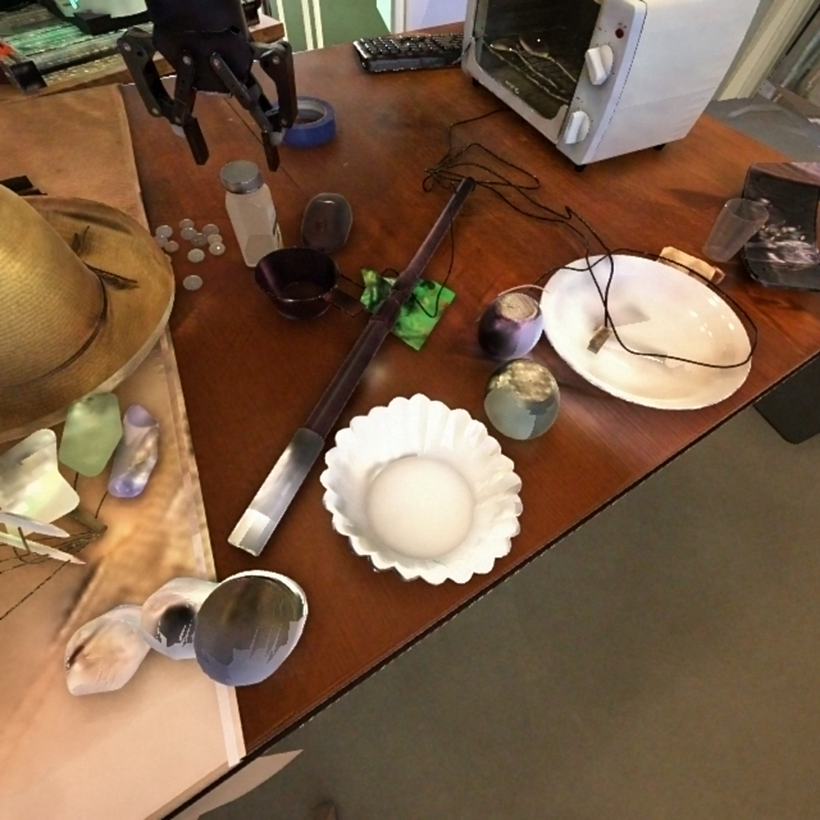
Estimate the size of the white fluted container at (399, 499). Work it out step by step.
Actual size ≈ 15.5 cm
Opposite edges: (362, 416), (482, 572)
Size in pixels = √((482 − 362)² + (572 − 416)²) = 197 px
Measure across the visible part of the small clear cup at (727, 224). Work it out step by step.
Actual size ≈ 4.8 cm
Opposite edges: (718, 215), (745, 242)
Size in pixels = √((745 − 718)² + (242 − 215)²) = 38 px
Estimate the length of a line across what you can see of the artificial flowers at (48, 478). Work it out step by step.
Actual size ≈ 10.1 cm
Opposite edges: (22, 440), (92, 540)
Size in pixels = √((92 − 22)² + (540 − 440)²) = 122 px
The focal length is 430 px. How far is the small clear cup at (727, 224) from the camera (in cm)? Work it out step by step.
Distance from the camera = focal length × actual size / size in pixels = 430 × 4.8 / 38 = 54.3 cm
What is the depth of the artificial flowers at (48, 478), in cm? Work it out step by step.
Distance from the camera = focal length × actual size / size in pixels = 430 × 10.1 / 122 = 35.6 cm
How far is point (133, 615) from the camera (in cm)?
30.8
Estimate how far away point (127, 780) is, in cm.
27.2
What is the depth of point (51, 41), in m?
0.774
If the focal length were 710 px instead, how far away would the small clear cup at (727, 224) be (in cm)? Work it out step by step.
Distance from the camera = focal length × actual size / size in pixels = 710 × 4.8 / 38 = 89.7 cm
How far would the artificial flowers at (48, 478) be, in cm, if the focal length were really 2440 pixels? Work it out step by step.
Distance from the camera = focal length × actual size / size in pixels = 2440 × 10.1 / 122 = 202.0 cm
